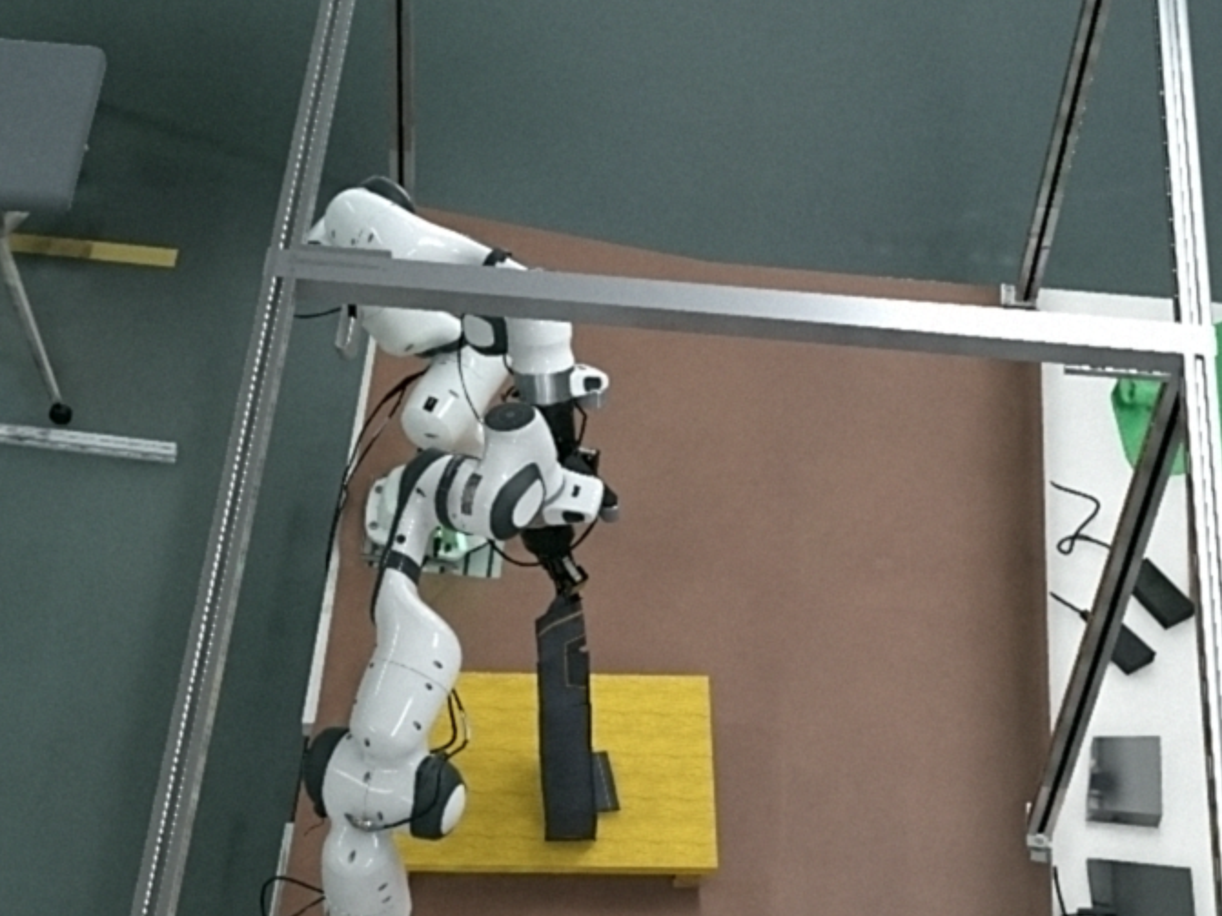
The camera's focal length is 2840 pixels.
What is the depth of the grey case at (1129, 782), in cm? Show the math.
Actual size ~ 11.9 cm
Edge pixels: (1087, 782), (1161, 782)
Apparent size = 1161 - 1087 = 74 px
Depth = focal length * actual size / apparent size = 2840 * 11.9 / 74 = 456.7 cm
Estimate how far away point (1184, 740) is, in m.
4.654
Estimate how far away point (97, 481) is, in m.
5.808
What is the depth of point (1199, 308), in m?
3.624
